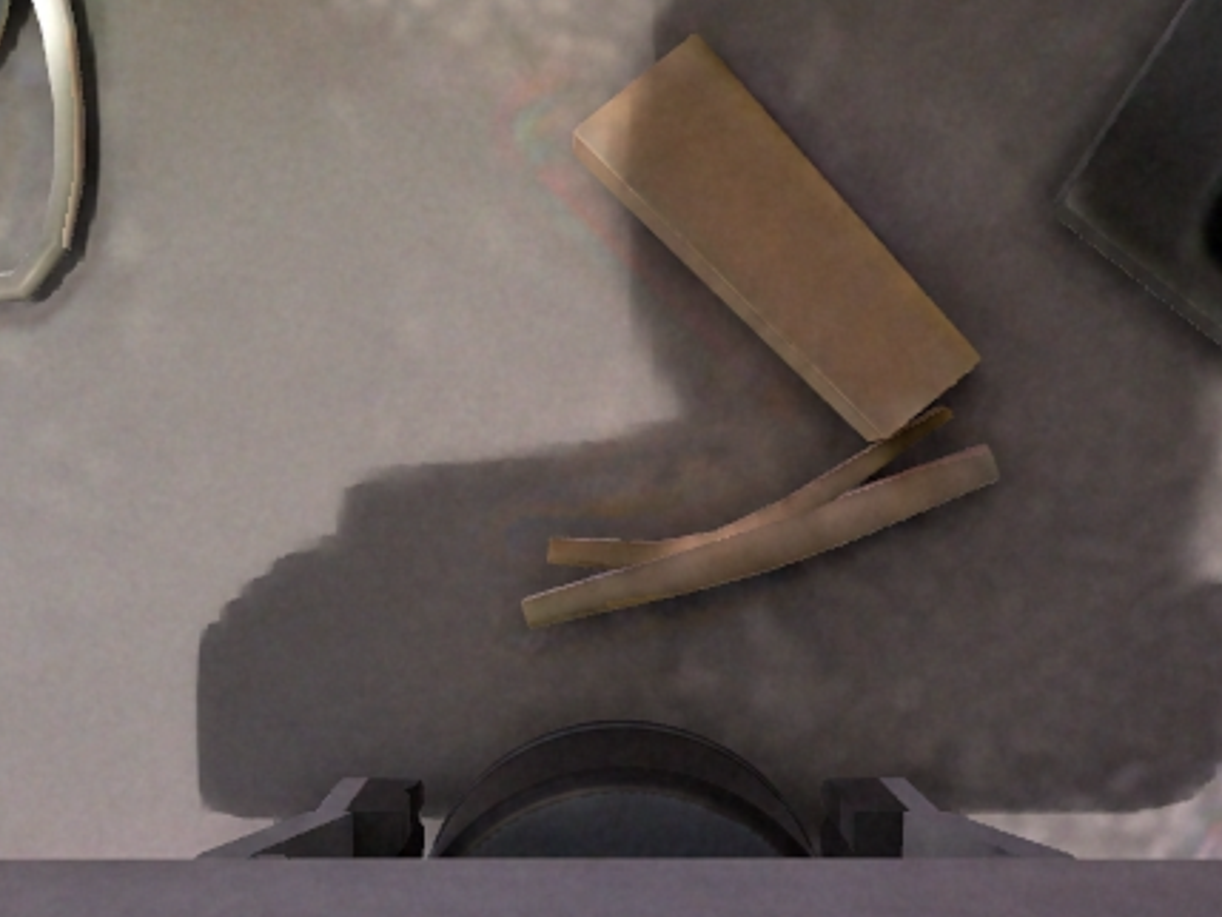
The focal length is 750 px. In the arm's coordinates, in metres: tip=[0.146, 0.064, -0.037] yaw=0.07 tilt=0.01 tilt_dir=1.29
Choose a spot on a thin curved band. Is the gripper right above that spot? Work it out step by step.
Thin curved band: pixel (69, 158)
Going straight down, the gripper lands at: (618, 787)
Gap right in the image ≈ -0.106 m
Gap up in the image ≈ 0.125 m
Image right, in the arm's axes = (cos(yaw), sin(yaw)) = (cos(0.07), sin(0.07)) = (0.998, 0.070)
Image up, in the arm's axes = (-sin(yaw), cos(yaw)) = (-0.070, 0.998)
Move = gap right * image right + gap up * image up = -0.106 * (0.998, 0.070) + 0.125 * (-0.070, 0.998) = (-0.115, 0.117) m
New position = tip + move = (0.146, 0.064) + (-0.115, 0.117) = (0.031, 0.181) m
Length of the move = sqrt((-0.115)^2 + 0.117^2) = 0.164 m
Lined up (within 0.02 m)? 0.164 >= 0.02, so no
